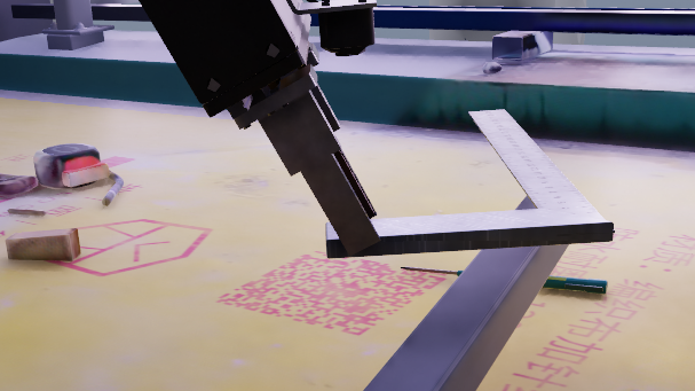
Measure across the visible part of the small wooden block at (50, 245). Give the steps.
Real size: about 6.8 cm
Endpoints: (7, 249), (79, 244)
Size in pixels = sqrt((79 - 7)^2 + (249 - 244)^2) = 72 px
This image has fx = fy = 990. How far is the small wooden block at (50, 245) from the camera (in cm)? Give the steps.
Depth = focal length * real size / size in pixels = 990 * 6.8 / 72 = 93.5 cm
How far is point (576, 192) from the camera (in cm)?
52.2
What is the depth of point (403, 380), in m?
0.411
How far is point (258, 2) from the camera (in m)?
0.372
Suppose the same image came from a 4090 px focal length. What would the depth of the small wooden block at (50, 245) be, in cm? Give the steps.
Depth = focal length * real size / size in pixels = 4090 * 6.8 / 72 = 386.3 cm
